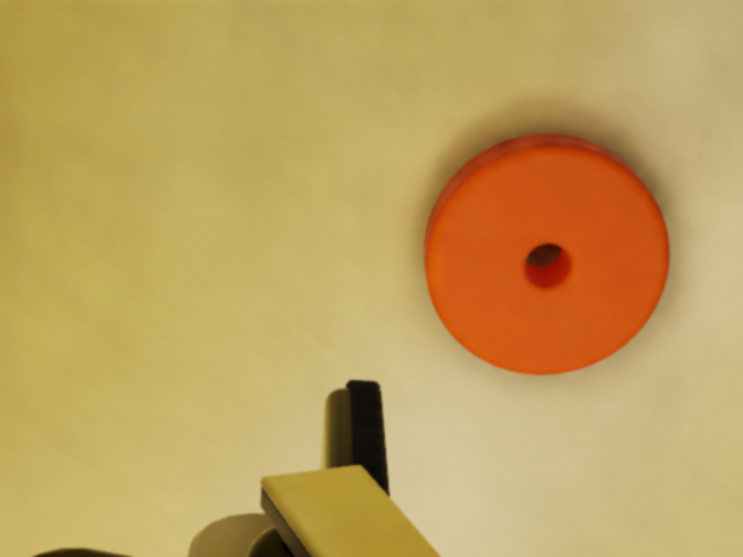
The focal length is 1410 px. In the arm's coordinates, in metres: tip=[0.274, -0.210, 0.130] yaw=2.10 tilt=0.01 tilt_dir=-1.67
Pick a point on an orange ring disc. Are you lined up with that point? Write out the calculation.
Orange ring disc: pixel (565, 185)
Spot straight below the gripper: (544, 324)
Offset right in the image ~ 0.000 m
Offset up in the image ~ 0.022 m
Image right, in the arm's axes = (cos(yaw), sin(yaw)) = (cos(2.10), sin(2.10)) = (-0.505, 0.863)
Image up, in the arm's axes = (-sin(yaw), cos(yaw)) = (-0.863, -0.505)
Move = offset right * image right + offset up * image up = 0.000 * (-0.505, 0.863) + 0.022 * (-0.863, -0.505) = (-0.019, -0.011) m
New position = tip + move = (0.274, -0.210) + (-0.019, -0.011) = (0.255, -0.221) m
Distance to move = sqrt((-0.019)**2 + (-0.011)**2) = 0.022 m
Lined up (within 0.02 m)? 0.022 >= 0.02, so no
